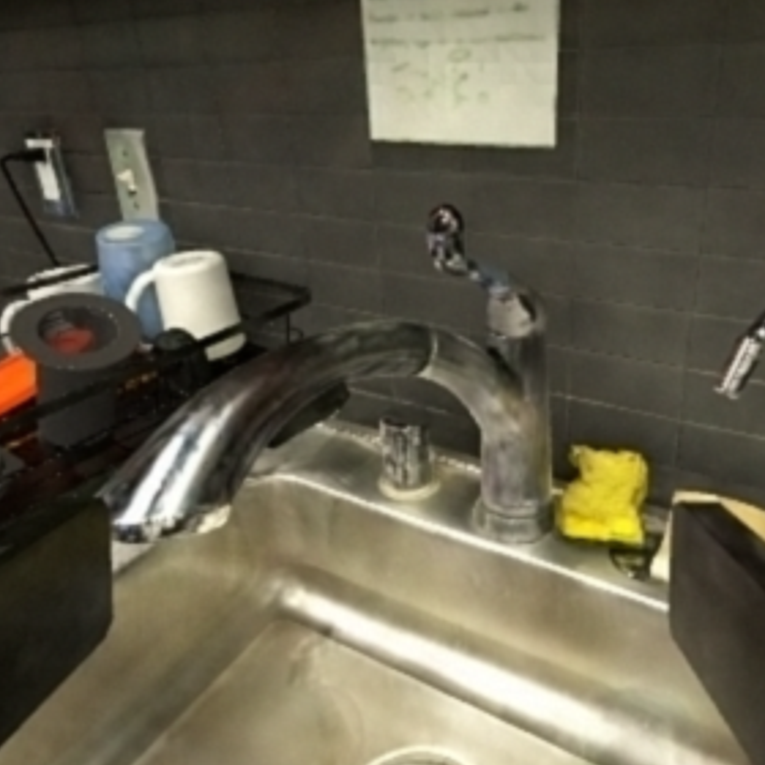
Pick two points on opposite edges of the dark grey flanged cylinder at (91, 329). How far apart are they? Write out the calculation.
True size ≈ 7.9 cm
Endpoints: (24, 357), (133, 313)
Size in the image = √((133 - 24)² + (357 - 313)²) = 118 px
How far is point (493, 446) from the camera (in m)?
0.459
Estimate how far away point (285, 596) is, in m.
0.592
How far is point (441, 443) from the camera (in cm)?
60.5
